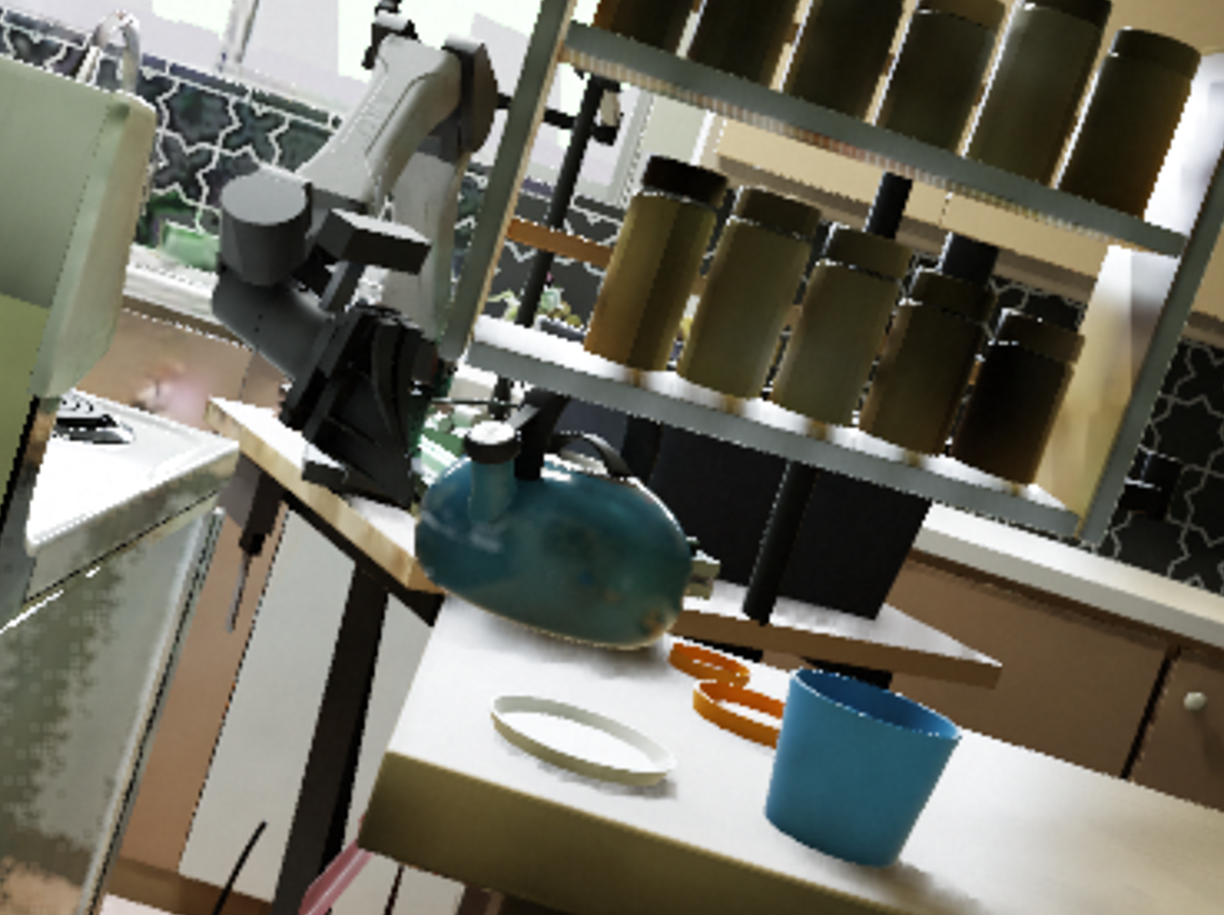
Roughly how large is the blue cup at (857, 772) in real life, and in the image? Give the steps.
Real size ≈ 8.1 cm
Edge pixels: (776, 746), (931, 797)
Size in the image = √((931 - 776)² + (797 - 746)²) = 163 px
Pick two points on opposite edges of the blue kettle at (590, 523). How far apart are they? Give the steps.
Real size ≈ 18.4 cm
Edge pixels: (435, 479), (689, 552)
Size in the image = √((689 - 435)² + (552 - 479)²) = 264 px
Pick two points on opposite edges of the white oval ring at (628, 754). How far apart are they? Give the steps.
Real size ≈ 9.8 cm
Edge pixels: (491, 711), (669, 770)
Size in the image = √((669 - 491)² + (770 - 711)²) = 188 px
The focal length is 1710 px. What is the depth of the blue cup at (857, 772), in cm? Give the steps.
Depth = focal length × real size / size in the image = 1710 × 8.1 / 163 = 85.0 cm
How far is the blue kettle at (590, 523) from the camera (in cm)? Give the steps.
Depth = focal length × real size / size in the image = 1710 × 18.4 / 264 = 119.2 cm
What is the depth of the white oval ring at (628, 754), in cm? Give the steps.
Depth = focal length × real size / size in the image = 1710 × 9.8 / 188 = 89.1 cm
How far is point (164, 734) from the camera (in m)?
2.612
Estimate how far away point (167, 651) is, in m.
1.441
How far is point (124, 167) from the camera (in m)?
0.846
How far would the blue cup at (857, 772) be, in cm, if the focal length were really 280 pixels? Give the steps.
Depth = focal length × real size / size in the image = 280 × 8.1 / 163 = 13.9 cm
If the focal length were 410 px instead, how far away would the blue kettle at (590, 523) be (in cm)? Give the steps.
Depth = focal length × real size / size in the image = 410 × 18.4 / 264 = 28.6 cm
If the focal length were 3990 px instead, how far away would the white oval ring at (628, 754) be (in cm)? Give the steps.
Depth = focal length × real size / size in the image = 3990 × 9.8 / 188 = 208.0 cm
